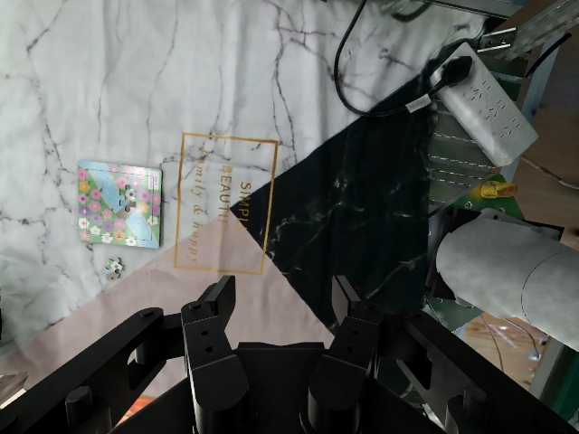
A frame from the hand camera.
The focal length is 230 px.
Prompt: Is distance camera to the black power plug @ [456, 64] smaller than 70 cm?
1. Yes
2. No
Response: 1

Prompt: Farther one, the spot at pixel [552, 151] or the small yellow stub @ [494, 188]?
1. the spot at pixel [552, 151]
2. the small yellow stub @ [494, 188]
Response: 1

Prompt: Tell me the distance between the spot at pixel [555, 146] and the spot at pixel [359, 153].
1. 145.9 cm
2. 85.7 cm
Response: 1

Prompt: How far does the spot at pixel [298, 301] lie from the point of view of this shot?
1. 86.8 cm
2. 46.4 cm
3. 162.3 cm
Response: 2

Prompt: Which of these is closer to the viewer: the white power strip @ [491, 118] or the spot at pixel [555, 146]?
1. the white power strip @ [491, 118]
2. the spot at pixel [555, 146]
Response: 1

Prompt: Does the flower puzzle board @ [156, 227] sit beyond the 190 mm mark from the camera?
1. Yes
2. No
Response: 1

